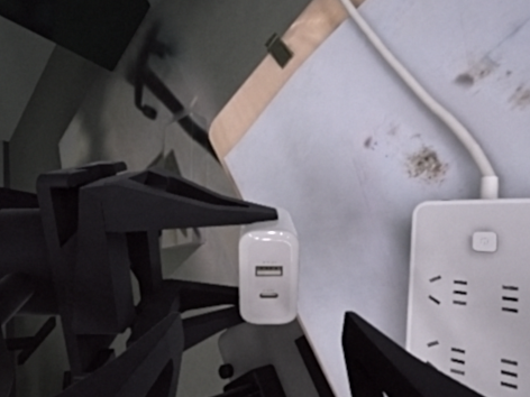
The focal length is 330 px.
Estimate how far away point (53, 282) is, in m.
0.151
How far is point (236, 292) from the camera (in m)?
0.192
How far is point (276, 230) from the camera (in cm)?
14.8
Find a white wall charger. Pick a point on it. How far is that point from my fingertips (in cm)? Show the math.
Where the fingertips would meet: pixel (262, 325), depth ≈ 11.4 cm
White wall charger: pixel (277, 254), depth ≈ 14.8 cm
Forward = object depth − fingertip depth = 14.8 − 11.4 = 3.4 cm
Right of the fingertips ≈ 0.8 cm
Down from the fingertips ≈ -2.1 cm
Distance = √(forward² + right² + down²) = √(3.4² + 0.8² + (-2.1)²) = 4.1 cm
